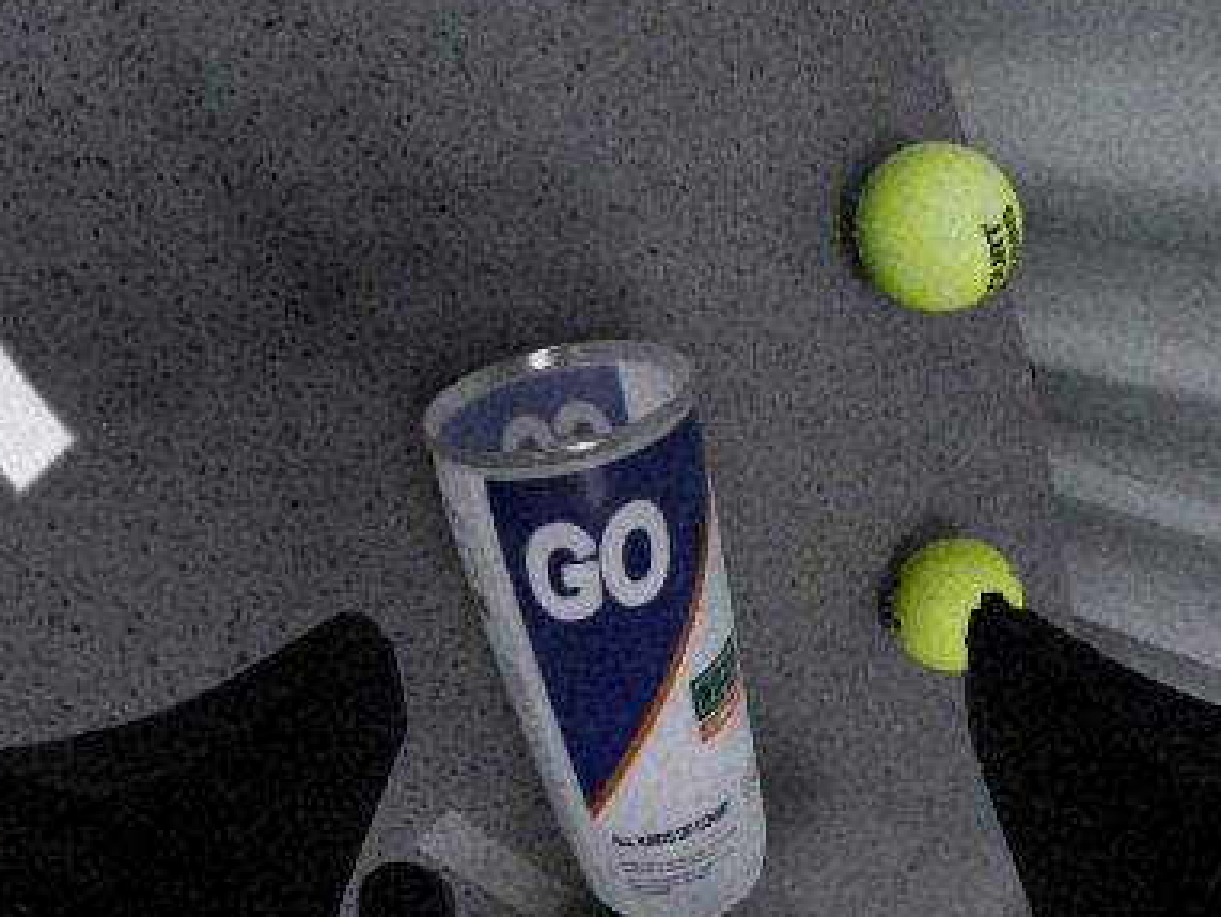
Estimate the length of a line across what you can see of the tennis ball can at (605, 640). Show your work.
Real span ≈ 6.8 cm
Opposite edges: (496, 658), (733, 620)
Apparent span = √((733 - 496)² + (658 - 620)²) = 240 px
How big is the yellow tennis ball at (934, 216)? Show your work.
Real span ≈ 6.3 cm
Opposite edges: (911, 147), (964, 305)
Apparent span = √((964 - 911)² + (305 - 147)²) = 167 px
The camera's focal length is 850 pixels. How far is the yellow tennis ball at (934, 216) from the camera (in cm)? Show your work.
Depth = focal length × real span / apparent span = 850 × 6.3 / 167 = 32.1 cm
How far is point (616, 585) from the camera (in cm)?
20.2
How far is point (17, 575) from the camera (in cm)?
16.1
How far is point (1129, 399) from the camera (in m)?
0.46
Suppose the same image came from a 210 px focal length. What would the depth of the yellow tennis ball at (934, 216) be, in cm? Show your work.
Depth = focal length × real span / apparent span = 210 × 6.3 / 167 = 7.9 cm
